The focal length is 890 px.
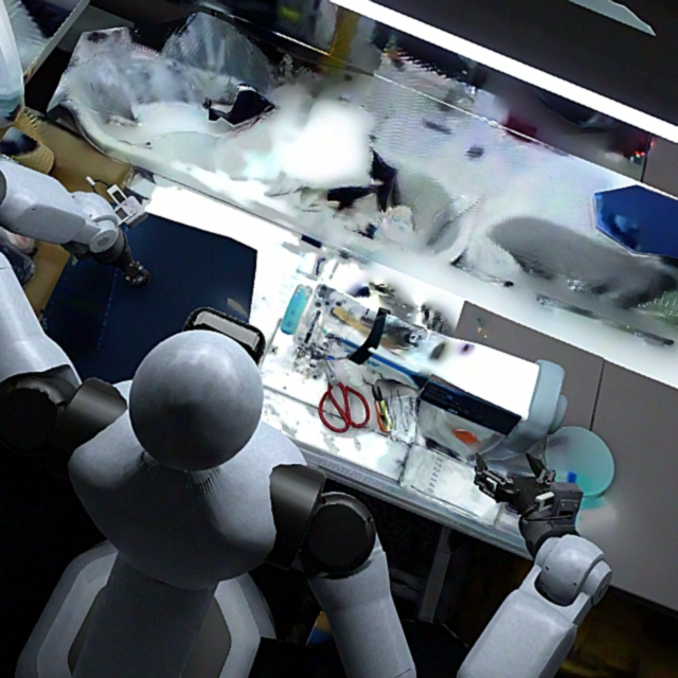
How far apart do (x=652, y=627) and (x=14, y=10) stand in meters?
2.064

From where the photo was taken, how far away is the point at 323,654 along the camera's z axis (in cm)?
185.6

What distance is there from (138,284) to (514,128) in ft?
3.476

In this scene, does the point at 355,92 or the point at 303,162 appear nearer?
the point at 303,162

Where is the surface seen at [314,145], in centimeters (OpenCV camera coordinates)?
(-5.8, -45.0, 206.5)

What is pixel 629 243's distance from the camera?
2.093m

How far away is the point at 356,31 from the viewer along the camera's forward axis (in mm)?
2279

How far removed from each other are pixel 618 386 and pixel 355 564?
1.005m

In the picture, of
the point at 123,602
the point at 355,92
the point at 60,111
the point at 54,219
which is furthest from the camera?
the point at 355,92

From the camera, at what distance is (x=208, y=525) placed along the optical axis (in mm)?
1055

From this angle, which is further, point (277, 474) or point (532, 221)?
point (532, 221)

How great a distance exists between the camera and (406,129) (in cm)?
216.0

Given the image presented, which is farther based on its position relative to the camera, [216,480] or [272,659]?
[272,659]

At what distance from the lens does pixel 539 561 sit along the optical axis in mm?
1236

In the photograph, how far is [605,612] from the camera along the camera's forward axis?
1.867 metres

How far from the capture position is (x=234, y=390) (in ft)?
2.903

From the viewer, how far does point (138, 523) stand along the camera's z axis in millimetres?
1086

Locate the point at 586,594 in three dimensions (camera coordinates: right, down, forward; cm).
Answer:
(33.3, 34.5, 119.5)

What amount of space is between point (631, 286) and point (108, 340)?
4.037 ft

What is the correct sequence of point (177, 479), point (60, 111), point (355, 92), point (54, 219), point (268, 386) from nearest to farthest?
point (177, 479)
point (54, 219)
point (268, 386)
point (60, 111)
point (355, 92)

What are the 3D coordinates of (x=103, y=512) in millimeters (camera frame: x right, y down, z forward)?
(-294, 216, 1107)

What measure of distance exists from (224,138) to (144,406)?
1.257 metres

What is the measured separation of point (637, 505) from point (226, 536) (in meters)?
1.032
